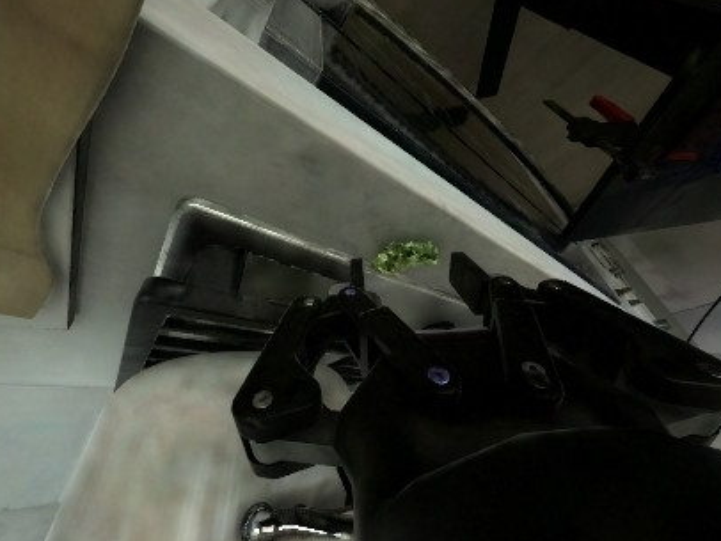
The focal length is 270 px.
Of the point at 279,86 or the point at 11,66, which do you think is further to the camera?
the point at 279,86

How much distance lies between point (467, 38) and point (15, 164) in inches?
44.98

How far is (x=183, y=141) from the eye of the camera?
0.107 metres

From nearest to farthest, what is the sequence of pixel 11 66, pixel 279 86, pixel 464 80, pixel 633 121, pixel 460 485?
1. pixel 460 485
2. pixel 11 66
3. pixel 279 86
4. pixel 633 121
5. pixel 464 80

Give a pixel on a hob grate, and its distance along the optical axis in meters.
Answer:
(212, 297), 0.149 meters

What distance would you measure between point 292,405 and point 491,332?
0.072 m

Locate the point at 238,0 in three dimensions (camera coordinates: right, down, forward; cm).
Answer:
(-10.8, -23.7, 20.6)

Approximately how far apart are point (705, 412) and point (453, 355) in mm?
65

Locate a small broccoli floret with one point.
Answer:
(386, 261)

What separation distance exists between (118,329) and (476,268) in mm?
338

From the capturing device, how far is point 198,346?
0.194 meters

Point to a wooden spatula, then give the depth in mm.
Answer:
(63,39), 62 mm

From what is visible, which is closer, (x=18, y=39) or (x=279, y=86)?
(x=18, y=39)

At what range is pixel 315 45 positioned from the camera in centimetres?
18.2

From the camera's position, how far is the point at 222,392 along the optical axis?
161 millimetres

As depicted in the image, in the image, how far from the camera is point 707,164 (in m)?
0.404

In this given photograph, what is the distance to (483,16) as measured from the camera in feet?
2.583

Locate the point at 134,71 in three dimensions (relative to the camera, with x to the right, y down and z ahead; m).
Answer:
(-0.081, -0.071, 0.084)

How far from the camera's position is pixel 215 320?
6.10 inches

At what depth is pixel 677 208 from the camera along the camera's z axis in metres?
0.504
